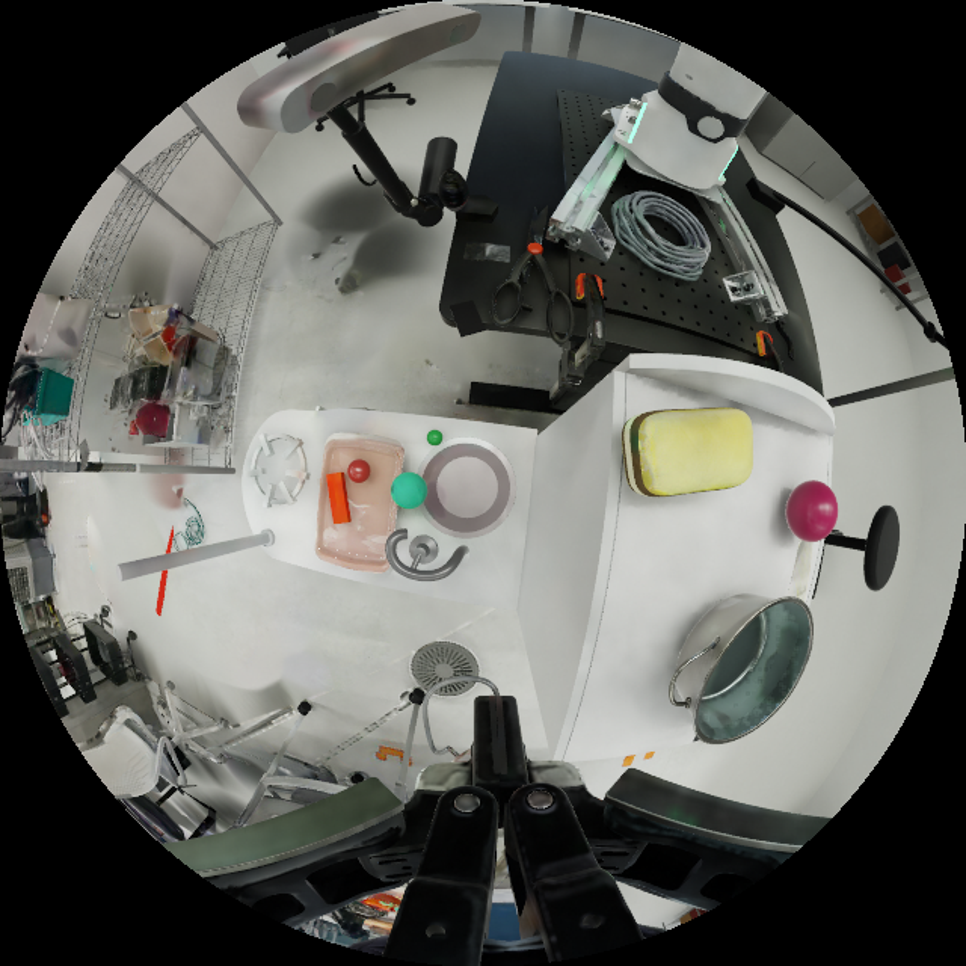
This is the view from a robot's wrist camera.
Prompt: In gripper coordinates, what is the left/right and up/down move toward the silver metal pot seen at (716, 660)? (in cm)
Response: Right: 13.7 cm and down: 3.4 cm

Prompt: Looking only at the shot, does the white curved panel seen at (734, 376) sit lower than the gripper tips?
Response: No

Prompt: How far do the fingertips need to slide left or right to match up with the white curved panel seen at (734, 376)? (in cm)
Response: Right: 15.5 cm

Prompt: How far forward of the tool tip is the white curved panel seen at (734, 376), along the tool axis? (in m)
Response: 0.074 m

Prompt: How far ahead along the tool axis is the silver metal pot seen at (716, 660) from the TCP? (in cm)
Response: 6.0 cm

